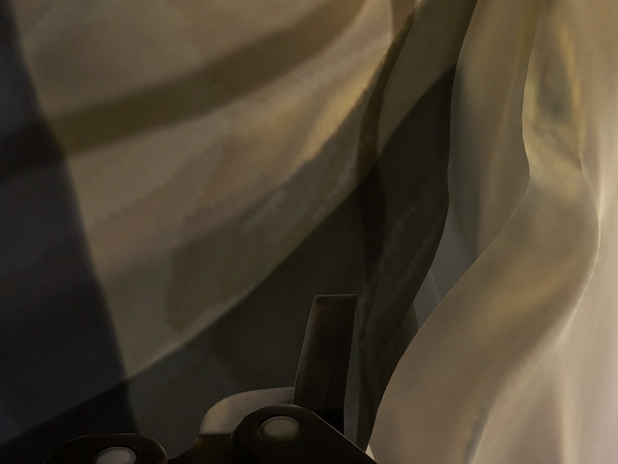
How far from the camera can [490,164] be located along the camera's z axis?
0.230m

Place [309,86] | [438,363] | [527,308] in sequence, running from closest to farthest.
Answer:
[438,363] → [527,308] → [309,86]

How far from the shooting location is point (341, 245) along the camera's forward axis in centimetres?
24.7

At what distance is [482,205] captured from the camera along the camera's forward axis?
0.235m

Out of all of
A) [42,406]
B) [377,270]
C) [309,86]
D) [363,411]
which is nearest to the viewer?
[309,86]

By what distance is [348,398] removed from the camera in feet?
0.432

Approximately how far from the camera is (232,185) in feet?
0.612

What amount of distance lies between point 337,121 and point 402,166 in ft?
0.201

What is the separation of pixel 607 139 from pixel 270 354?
96 millimetres

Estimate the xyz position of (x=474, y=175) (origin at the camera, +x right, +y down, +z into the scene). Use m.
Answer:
(0.046, -0.016, 0.267)

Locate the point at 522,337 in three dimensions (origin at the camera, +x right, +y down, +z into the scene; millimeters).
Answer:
(35, 17, 157)

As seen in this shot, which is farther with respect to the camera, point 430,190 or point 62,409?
point 430,190

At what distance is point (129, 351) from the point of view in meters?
0.210

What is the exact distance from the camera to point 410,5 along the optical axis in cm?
20.5

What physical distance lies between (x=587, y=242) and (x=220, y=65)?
2.93 inches

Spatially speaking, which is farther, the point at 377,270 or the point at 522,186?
the point at 377,270

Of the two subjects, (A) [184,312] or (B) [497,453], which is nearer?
(B) [497,453]

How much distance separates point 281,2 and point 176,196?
0.040m

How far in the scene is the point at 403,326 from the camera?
34.7 centimetres

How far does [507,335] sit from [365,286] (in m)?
0.116

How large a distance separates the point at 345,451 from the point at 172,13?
3.04 inches

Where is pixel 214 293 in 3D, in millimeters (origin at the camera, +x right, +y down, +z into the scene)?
(-21, 13, 215)

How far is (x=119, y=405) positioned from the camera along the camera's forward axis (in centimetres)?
22.3
